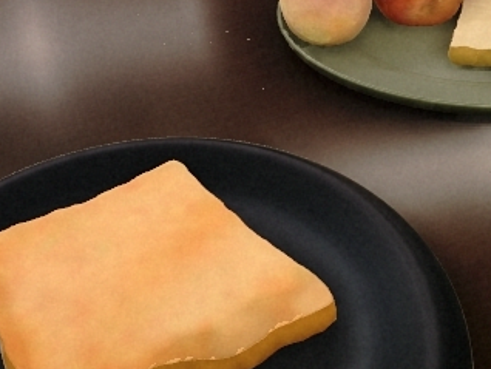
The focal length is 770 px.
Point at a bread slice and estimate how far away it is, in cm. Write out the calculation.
Pixel: (193, 291)
Edges: (1, 351), (268, 241)
Size in the image = sqrt((268 - 1)^2 + (351 - 241)^2) = 289 px
Real size ≈ 11.7 cm
Distance = focal length * real size / size in the image = 770 * 11.7 / 289 = 31.2 cm
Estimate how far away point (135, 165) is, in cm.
40.9
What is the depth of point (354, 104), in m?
0.459
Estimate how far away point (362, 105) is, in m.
0.456
